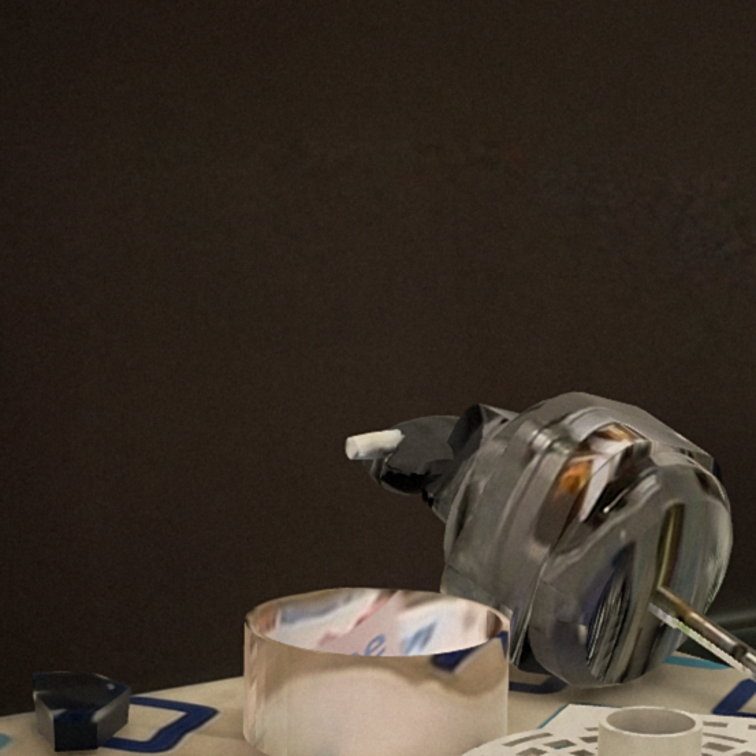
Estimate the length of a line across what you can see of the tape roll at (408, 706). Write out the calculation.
True size ≈ 7.9 cm
Edge pixels: (244, 677), (508, 683)
Size in the image = sqrt((508 - 244)^2 + (683 - 677)^2) = 264 px
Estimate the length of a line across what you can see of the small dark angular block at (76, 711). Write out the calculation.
True size ≈ 2.8 cm
Edge pixels: (35, 711), (128, 711)
Size in the image = 128 - 35 = 93 px
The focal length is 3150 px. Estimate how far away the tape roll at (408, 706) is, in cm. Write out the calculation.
Distance = focal length * true size / size in the image = 3150 * 7.9 / 264 = 94.3 cm
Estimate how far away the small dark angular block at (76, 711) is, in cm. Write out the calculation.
Distance = focal length * true size / size in the image = 3150 * 2.8 / 93 = 94.8 cm
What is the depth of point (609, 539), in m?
0.98
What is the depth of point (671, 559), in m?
1.00
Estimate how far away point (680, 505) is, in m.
0.99
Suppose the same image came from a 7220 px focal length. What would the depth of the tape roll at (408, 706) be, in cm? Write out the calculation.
Distance = focal length * true size / size in the image = 7220 * 7.9 / 264 = 216.1 cm
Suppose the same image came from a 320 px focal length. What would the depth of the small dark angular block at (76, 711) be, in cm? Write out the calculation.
Distance = focal length * true size / size in the image = 320 * 2.8 / 93 = 9.6 cm
